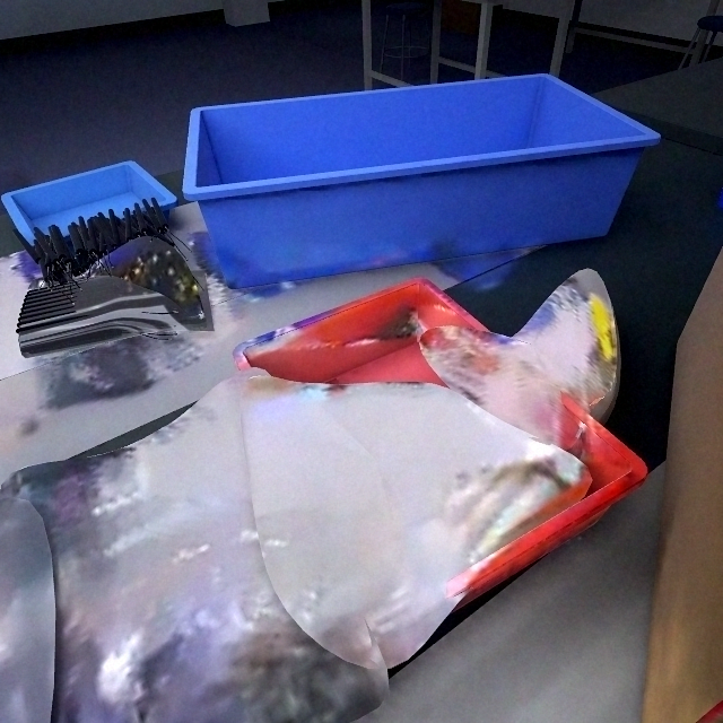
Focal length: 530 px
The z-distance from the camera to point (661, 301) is 26 in.
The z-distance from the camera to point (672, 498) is 16 in.
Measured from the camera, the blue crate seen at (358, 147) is 35 in away.
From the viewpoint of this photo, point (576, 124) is 32 in away.
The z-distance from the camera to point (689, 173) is 37 in.
